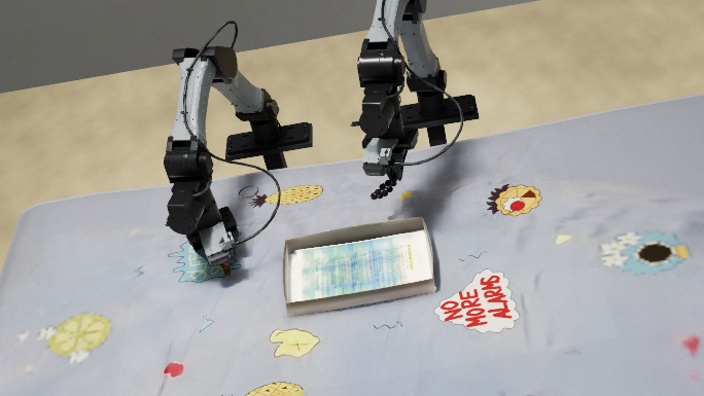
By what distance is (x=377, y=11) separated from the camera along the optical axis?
206.7 cm

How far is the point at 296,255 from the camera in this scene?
2180mm

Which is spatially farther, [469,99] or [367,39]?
[469,99]

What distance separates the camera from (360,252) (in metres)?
2.16

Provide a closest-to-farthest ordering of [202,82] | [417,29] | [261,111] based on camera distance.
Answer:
[202,82] < [417,29] < [261,111]

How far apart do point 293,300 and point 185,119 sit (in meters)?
0.41

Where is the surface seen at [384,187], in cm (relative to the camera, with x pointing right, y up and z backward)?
(6.5, 2.1, -211.3)

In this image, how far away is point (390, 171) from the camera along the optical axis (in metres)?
2.13

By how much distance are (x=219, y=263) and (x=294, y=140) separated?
19.43 inches

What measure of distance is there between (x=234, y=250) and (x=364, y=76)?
474 millimetres

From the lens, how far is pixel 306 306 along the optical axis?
2036 mm

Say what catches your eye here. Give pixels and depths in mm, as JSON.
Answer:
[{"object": "grey cardboard box lid", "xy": [287, 258], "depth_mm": 2175}]

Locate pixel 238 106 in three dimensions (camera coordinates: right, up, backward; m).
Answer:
(-0.254, 0.205, -2.376)

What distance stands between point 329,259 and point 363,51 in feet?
1.43

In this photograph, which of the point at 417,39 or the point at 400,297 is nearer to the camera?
the point at 400,297

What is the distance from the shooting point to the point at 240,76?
229.7 cm

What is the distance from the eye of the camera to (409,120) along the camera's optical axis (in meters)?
2.48

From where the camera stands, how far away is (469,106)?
8.130 ft
